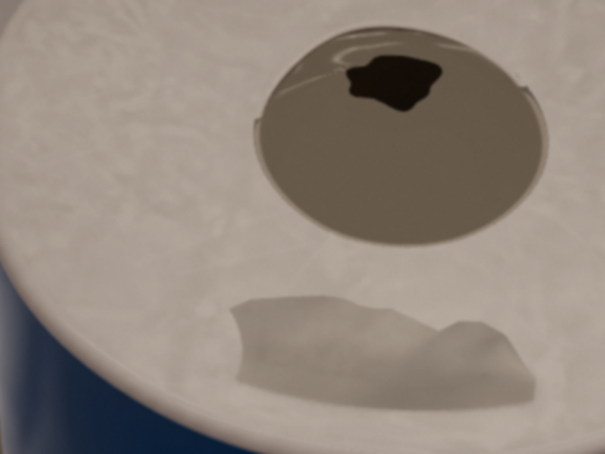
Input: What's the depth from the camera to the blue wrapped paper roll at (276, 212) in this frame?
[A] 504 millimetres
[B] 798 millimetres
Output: A
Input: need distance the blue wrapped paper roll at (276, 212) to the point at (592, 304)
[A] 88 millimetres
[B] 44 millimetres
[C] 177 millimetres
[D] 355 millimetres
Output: B
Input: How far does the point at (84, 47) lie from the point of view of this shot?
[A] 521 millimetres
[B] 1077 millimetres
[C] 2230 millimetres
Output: A
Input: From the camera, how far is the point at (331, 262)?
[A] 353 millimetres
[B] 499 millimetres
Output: B
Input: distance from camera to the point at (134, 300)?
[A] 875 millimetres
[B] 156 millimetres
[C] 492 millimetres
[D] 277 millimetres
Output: C
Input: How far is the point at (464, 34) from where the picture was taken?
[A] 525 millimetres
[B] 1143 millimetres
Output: A
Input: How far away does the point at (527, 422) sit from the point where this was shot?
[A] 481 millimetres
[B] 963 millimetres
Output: A
